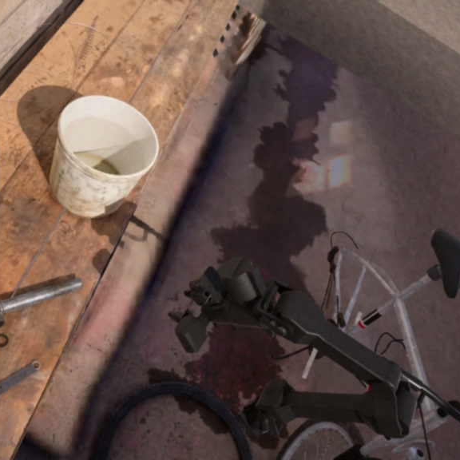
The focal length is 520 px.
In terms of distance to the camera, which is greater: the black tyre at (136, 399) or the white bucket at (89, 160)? The black tyre
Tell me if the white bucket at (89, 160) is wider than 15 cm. Yes
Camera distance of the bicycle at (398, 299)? 188 cm
